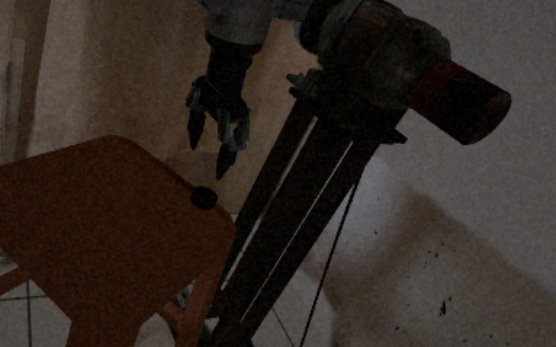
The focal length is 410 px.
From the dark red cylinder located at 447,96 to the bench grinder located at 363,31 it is 159 millimeters.
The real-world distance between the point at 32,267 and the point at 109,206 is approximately 125 millimeters.
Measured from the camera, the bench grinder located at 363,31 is 626 millimeters away.
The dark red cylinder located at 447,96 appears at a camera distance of 557 millimeters.
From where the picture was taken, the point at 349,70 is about 648 millimeters away.
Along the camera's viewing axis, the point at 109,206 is 529 millimeters out.
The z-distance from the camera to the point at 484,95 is 537 millimeters.
